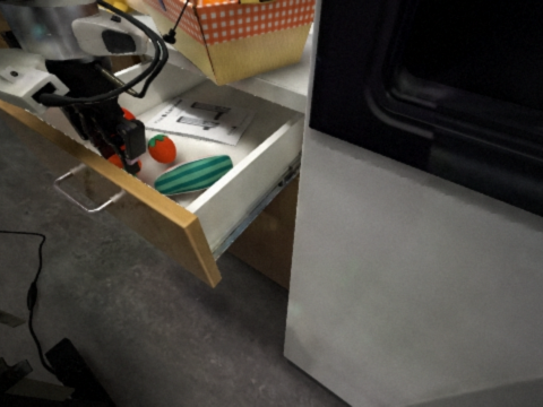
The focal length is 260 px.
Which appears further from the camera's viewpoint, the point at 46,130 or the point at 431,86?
the point at 46,130

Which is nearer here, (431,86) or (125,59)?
(431,86)

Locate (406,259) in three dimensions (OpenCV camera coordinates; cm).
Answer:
(12.0, 4.9, 22.4)

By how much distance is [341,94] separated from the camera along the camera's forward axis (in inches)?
6.40

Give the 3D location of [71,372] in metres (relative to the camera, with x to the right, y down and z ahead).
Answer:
(-0.611, 0.523, 0.860)

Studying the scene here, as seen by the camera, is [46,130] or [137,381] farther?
[137,381]

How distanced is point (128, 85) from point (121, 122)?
121mm

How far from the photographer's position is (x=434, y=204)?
6.84 inches

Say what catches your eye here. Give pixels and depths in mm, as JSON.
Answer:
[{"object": "red plush toy", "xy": [160, 144], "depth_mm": 476}, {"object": "paper sheet", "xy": [221, 117], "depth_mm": 611}]

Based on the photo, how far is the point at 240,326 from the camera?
1.003 meters

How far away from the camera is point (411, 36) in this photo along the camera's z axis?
15.5cm

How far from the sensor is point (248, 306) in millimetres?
1048

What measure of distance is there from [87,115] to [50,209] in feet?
4.368

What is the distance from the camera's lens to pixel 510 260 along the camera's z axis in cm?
16.6

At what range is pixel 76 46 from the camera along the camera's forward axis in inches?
11.83

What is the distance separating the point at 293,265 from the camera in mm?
364

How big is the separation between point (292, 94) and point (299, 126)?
81 mm

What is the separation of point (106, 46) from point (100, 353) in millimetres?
1046
